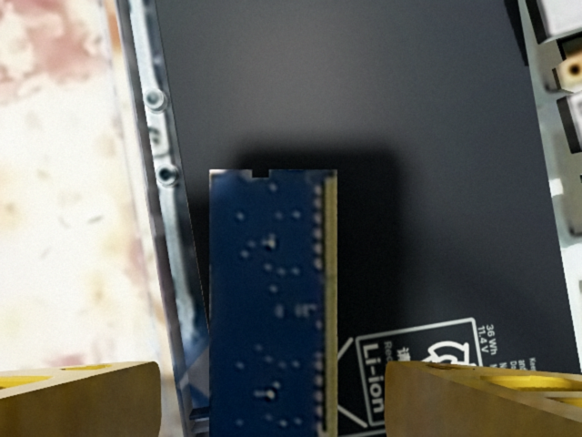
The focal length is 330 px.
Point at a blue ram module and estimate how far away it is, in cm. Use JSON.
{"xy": [257, 366], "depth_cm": 7.6}
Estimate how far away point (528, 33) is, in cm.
8.6
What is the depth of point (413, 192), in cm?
7.8
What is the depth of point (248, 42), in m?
0.078
